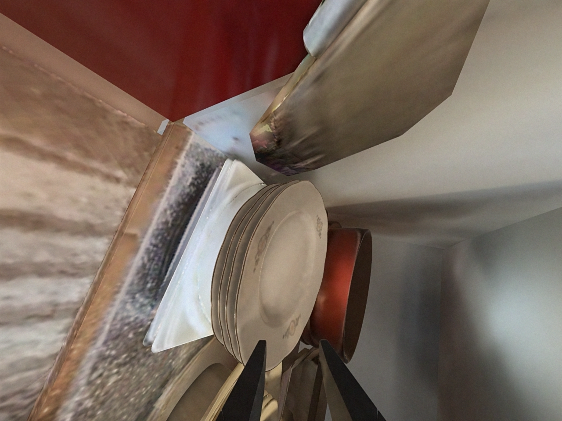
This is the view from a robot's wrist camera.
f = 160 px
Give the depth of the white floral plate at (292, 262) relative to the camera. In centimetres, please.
Estimated at 18.8 cm.
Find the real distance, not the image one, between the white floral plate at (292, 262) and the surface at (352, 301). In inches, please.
Estimated: 12.7 in.
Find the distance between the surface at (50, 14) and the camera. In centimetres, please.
Around 8.4 cm.
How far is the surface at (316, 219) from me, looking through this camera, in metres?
Roughly 0.215 m from the viewpoint.
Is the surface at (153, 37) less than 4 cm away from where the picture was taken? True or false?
False
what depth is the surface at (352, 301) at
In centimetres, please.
40.8 cm or so.
